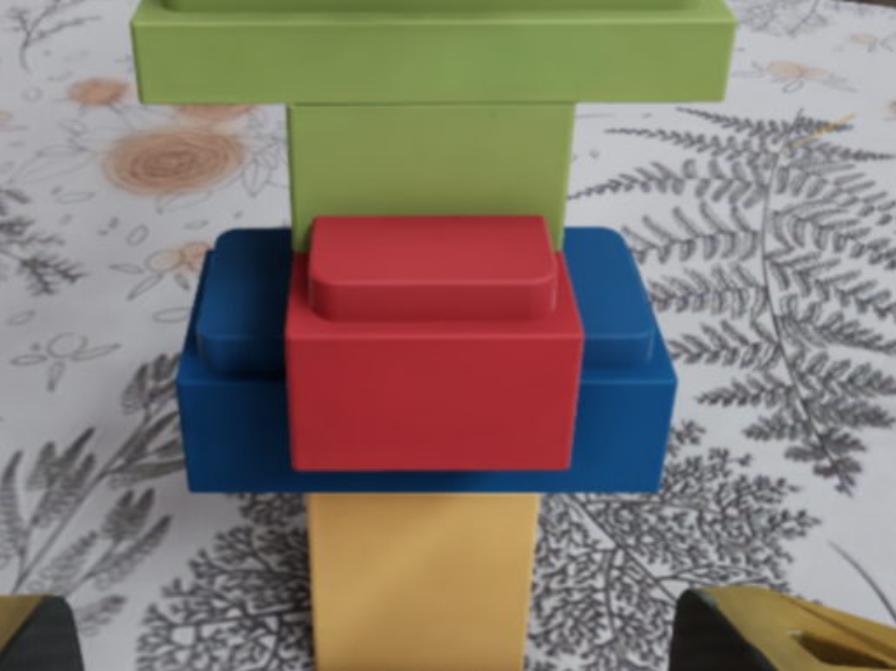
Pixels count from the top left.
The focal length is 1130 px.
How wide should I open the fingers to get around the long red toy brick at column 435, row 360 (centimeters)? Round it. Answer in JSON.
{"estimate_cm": 3}

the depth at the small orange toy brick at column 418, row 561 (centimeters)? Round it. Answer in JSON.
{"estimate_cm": 16}

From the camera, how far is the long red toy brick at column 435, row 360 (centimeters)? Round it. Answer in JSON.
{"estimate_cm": 12}

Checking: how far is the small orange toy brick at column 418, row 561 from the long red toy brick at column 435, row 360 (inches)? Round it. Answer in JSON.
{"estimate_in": 2}

